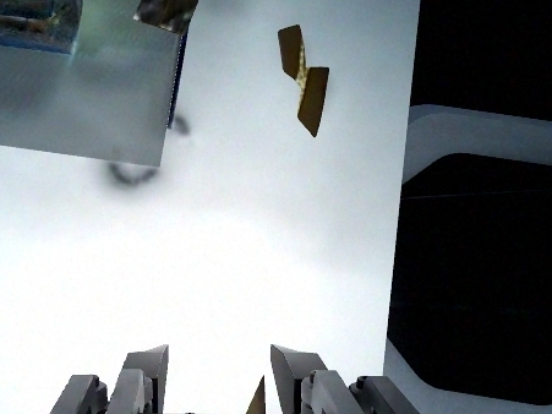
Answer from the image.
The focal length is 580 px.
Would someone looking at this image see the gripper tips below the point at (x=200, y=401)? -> No.
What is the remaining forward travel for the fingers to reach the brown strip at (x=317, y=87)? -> 11.7 cm in the pointing direction.
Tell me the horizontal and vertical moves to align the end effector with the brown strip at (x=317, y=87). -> You'd go 5.8 cm right and 11.9 cm up.
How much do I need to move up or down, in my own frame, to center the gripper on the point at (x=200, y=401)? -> Go 4.6 cm down.
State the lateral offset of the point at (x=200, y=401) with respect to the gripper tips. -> 0.8 cm left to line up with the point at (x=200, y=401).
